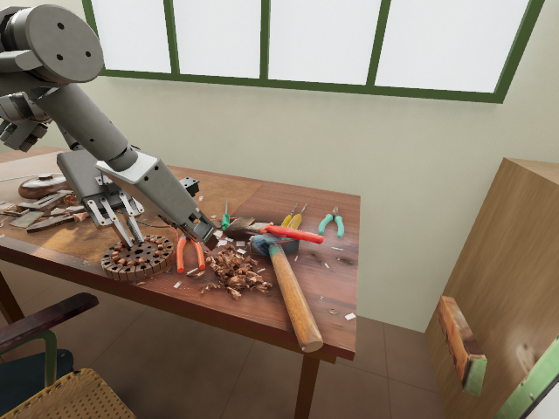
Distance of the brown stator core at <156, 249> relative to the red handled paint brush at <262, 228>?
22.3 cm
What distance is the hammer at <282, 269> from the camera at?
47.8 cm
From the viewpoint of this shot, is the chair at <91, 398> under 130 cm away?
yes
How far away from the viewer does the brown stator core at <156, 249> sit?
52.5 cm
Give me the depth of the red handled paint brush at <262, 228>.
58.4 cm
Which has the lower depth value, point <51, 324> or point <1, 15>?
point <1, 15>
